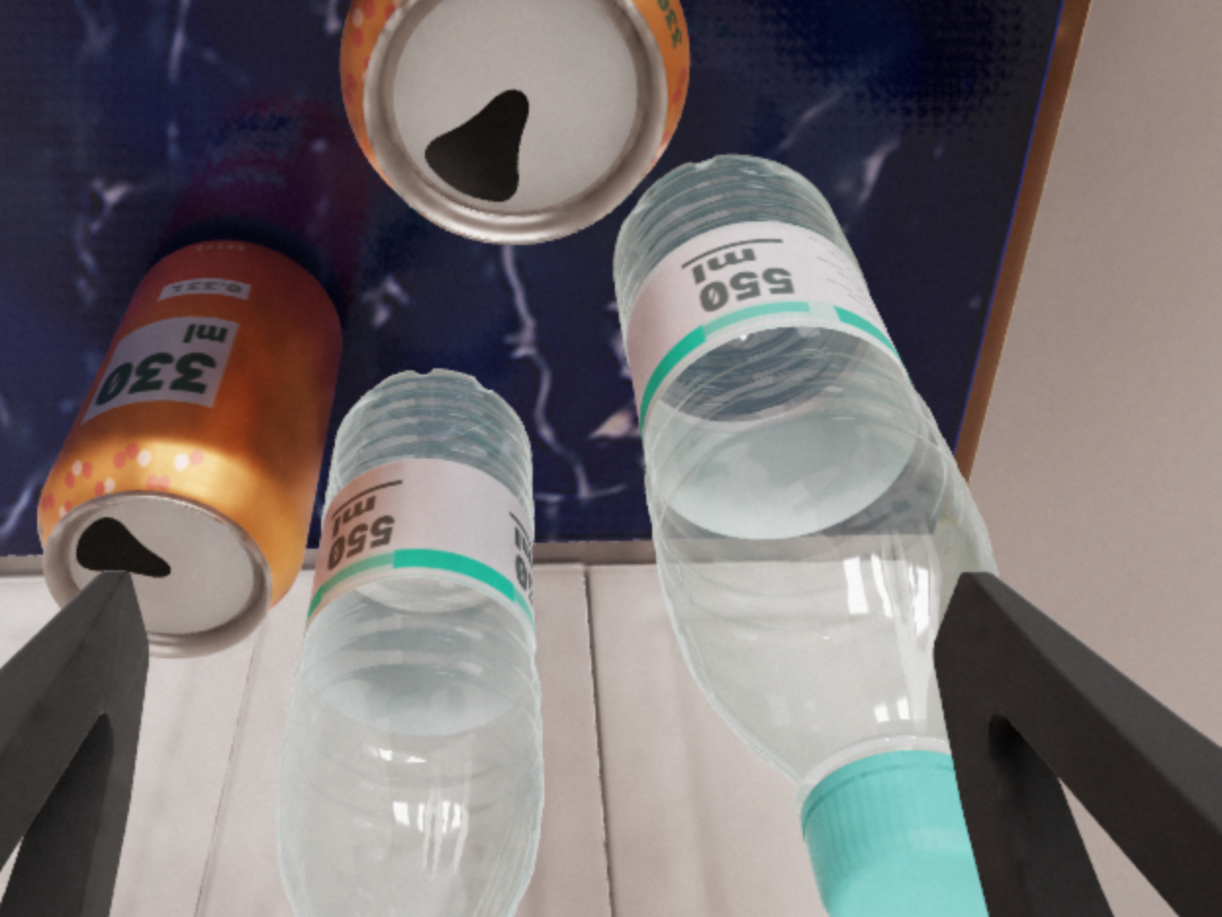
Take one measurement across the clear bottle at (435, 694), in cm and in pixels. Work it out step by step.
Actual span: about 6.1 cm
Edges: (292, 686), (540, 701)
Span in pixels = sqrt((540 - 292)^2 + (701 - 686)^2) = 248 px
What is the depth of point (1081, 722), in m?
0.10
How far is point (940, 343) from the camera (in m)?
0.38
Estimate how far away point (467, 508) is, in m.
0.33
